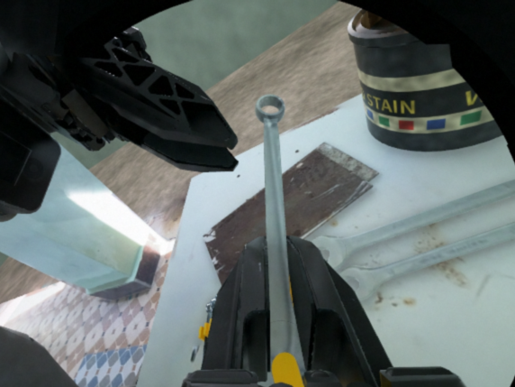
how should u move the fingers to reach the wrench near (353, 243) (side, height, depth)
Right 77 millimetres / down 53 millimetres / forward 76 millimetres.
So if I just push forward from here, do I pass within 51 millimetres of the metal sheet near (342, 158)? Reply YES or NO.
NO.
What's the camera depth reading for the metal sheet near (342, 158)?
278 millimetres.
